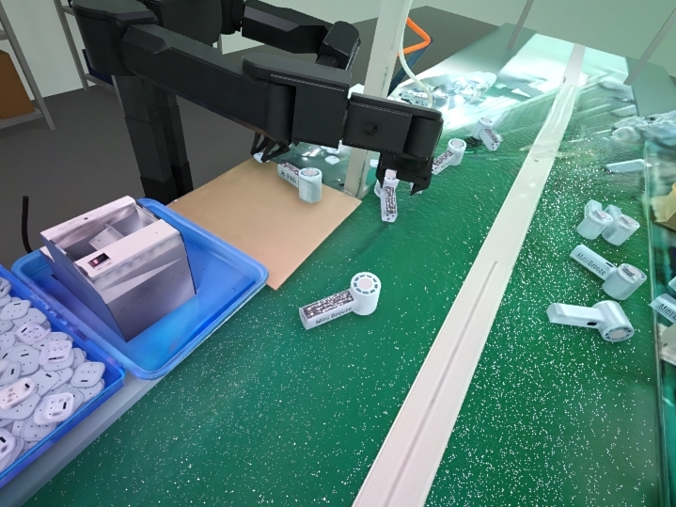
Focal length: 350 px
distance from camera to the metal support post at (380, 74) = 674 mm
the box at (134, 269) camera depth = 456 mm
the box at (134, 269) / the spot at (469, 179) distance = 933 mm
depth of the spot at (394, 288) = 700 mm
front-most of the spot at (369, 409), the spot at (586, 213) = the spot at (369, 409)
